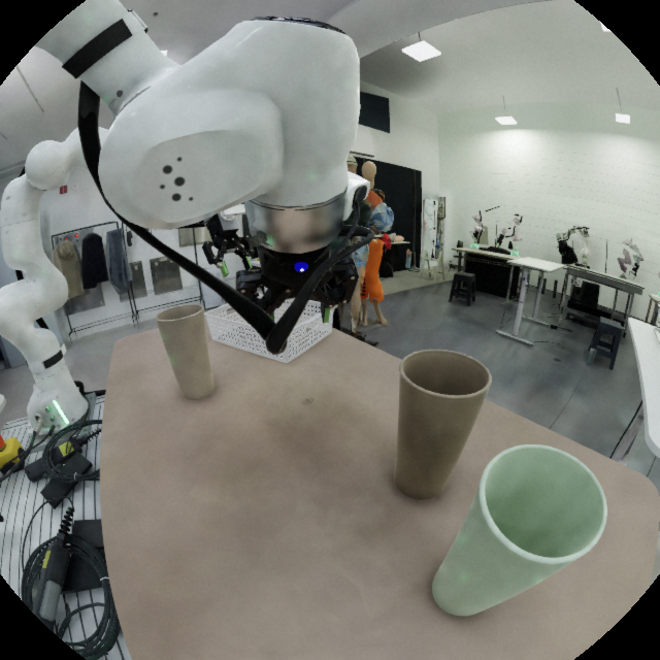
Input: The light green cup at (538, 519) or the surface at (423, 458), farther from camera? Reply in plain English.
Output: Between the light green cup at (538, 519) and the surface at (423, 458), the greater distance from the camera belongs to the surface at (423, 458).
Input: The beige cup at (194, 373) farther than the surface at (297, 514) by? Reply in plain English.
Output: How much farther the beige cup at (194, 373) is than the surface at (297, 514) from the camera: 179 millimetres.
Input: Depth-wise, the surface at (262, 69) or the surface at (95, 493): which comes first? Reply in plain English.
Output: From the camera's viewpoint, the closer of the surface at (262, 69) and the surface at (95, 493) is the surface at (262, 69).
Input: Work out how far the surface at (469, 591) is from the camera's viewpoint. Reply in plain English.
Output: The camera sees the surface at (469, 591) at a depth of 114 millimetres.
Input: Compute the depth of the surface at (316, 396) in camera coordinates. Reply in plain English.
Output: Seen from the camera, the surface at (316, 396) lies at a depth of 481 millimetres.
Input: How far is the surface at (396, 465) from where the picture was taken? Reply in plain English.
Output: The camera is separated from the surface at (396, 465) by 286 millimetres.
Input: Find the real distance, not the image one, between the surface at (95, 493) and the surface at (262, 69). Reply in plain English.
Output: The distance separating the surface at (95, 493) and the surface at (262, 69) is roughly 700 millimetres.
